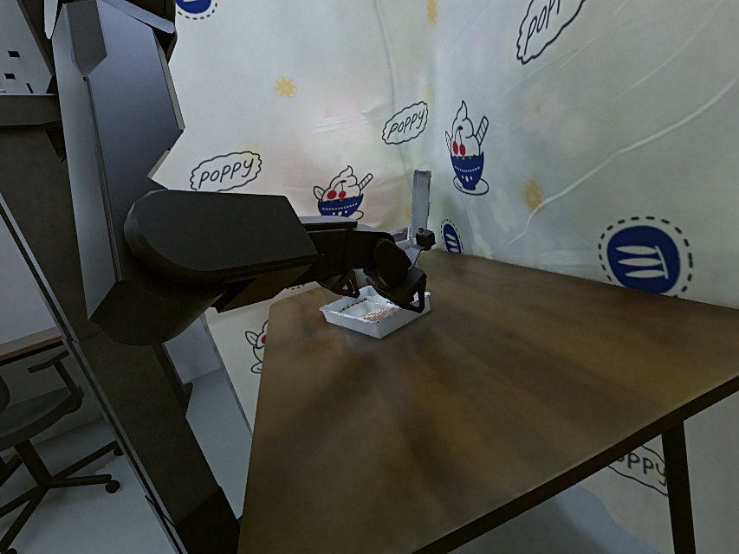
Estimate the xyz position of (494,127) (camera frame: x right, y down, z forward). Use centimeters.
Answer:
(25.6, -30.5, 71.7)

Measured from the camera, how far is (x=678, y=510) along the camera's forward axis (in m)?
0.47

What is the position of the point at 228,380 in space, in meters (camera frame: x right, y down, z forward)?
(-0.496, 0.365, 1.297)

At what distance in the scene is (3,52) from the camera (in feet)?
1.78

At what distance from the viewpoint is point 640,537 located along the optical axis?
738 millimetres

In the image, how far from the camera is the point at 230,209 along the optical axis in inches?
12.77

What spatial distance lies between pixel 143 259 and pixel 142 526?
1.73 metres

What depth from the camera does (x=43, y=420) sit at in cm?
159.5

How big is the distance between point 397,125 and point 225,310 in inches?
38.27

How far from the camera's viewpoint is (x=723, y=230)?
0.40 meters

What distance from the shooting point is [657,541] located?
0.70 m

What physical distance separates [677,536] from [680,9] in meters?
0.68

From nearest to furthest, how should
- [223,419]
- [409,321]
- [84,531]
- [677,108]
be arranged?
[677,108] → [409,321] → [84,531] → [223,419]

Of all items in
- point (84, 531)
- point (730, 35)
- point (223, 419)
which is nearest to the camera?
point (730, 35)

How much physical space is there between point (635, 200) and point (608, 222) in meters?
0.06

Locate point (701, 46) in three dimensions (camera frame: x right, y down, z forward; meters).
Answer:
(0.363, -0.252, 0.373)

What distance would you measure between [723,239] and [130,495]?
2231mm

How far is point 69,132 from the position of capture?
33.2cm

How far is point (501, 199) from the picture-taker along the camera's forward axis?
0.78 m

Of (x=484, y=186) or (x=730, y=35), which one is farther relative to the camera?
(x=484, y=186)

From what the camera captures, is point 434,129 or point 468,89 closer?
point 468,89

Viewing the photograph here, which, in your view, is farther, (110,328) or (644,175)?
(644,175)

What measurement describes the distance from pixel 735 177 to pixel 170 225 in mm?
566
